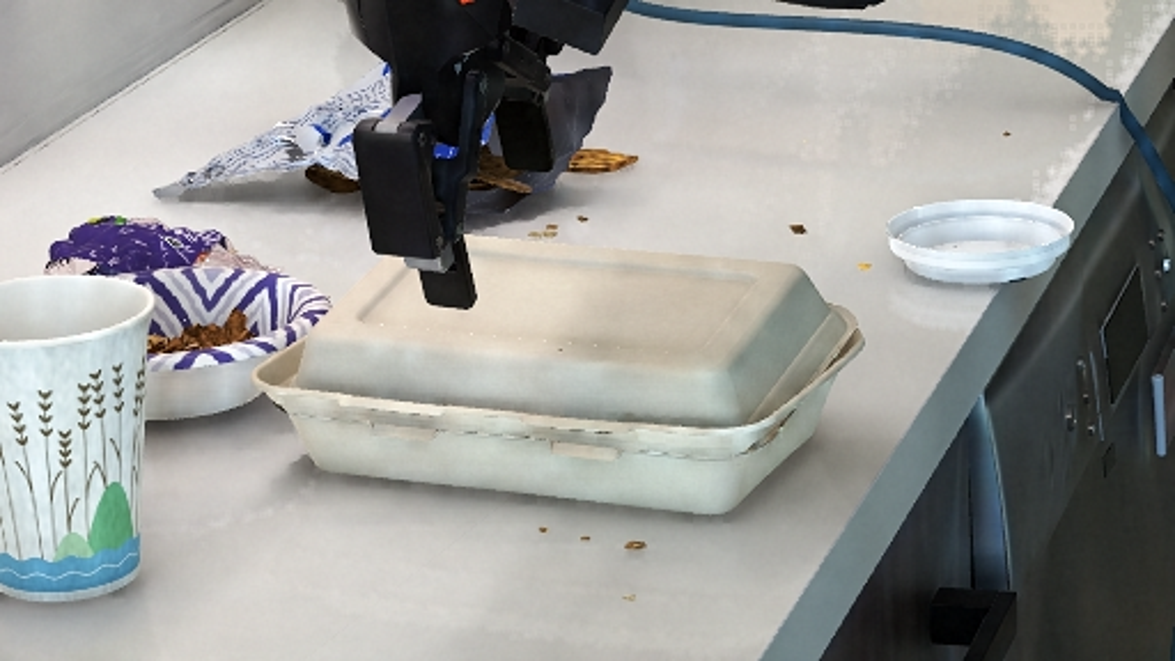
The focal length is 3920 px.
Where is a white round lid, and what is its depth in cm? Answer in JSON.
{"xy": [960, 239], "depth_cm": 197.2}
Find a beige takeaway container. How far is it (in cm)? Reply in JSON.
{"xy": [652, 356], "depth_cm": 161.7}
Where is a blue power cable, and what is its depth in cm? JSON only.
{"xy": [1139, 141], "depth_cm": 223.9}
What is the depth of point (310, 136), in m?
2.101
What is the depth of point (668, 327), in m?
1.646
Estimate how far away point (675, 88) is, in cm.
229.7
